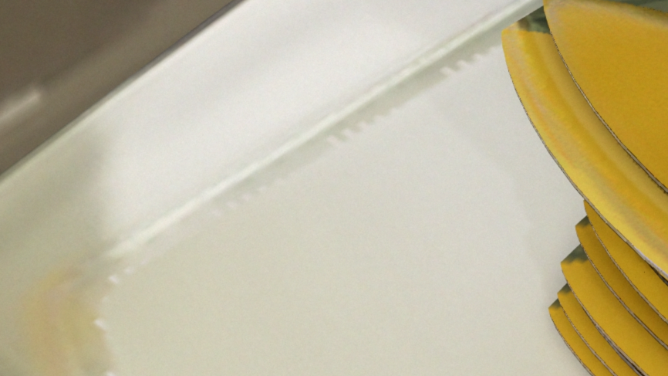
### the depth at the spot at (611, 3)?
Looks like 53.5 centimeters.

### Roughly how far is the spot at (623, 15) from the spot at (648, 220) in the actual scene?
Best guess: 5.0 centimeters.

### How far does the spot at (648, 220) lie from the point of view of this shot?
Roughly 49.7 centimeters.

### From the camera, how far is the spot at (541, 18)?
About 54.1 centimeters.

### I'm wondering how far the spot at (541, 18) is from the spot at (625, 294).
I'd say 5.2 centimeters.

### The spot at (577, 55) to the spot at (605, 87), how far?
1.0 centimeters

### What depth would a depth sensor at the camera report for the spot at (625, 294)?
About 52.6 centimeters.

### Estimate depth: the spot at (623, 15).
53.2 centimeters.

